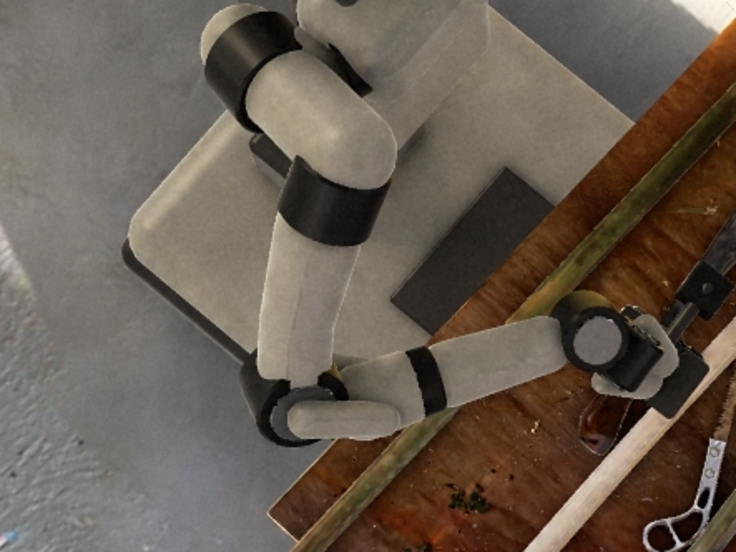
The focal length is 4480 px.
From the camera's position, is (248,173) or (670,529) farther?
(248,173)

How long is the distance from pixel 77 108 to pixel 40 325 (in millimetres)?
260

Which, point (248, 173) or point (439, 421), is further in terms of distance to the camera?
point (248, 173)

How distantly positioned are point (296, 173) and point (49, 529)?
1.273 meters

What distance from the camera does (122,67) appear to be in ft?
17.156

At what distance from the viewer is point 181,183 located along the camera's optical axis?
4.995 metres

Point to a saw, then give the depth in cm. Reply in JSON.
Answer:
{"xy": [711, 464], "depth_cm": 437.4}

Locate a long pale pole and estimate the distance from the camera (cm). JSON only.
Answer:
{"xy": [580, 514], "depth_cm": 435.4}

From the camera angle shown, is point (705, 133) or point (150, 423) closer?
point (705, 133)

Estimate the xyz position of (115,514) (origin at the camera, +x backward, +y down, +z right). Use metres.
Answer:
(-5.108, 0.271, -0.287)

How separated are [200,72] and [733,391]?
105.4 centimetres

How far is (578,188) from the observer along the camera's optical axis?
4458 millimetres

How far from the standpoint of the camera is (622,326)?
4125 millimetres

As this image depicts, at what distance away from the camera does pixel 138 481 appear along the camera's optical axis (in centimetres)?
511.6

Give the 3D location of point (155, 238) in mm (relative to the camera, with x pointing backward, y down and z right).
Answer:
(-4982, -41, -236)

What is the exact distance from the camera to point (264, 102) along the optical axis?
3968 millimetres

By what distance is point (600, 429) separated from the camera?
4.370 m

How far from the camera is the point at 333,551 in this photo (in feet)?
14.395

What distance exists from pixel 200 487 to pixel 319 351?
1.109m
